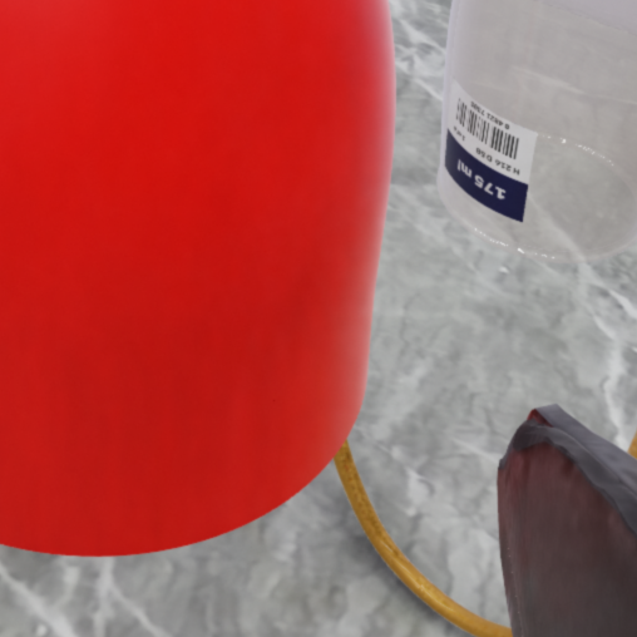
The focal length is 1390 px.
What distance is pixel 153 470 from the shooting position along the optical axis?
0.17 meters

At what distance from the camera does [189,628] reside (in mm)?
386

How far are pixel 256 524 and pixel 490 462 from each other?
80 millimetres

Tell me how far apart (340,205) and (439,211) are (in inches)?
14.64

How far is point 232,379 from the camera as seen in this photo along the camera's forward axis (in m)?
0.17

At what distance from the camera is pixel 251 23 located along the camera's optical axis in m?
0.14

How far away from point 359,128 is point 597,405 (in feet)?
1.06

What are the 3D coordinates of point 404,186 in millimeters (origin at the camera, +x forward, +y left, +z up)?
(542, -33, 51)

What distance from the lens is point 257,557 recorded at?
0.41 metres

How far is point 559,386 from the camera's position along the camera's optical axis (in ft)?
1.55

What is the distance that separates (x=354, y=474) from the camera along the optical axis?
1.290 ft

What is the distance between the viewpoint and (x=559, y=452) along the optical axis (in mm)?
133

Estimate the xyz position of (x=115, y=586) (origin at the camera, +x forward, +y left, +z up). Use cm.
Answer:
(39.2, 5.8, -7.6)

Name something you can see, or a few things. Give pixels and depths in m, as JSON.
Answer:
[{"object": "red wine glass", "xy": [93, 271], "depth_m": 0.152}]
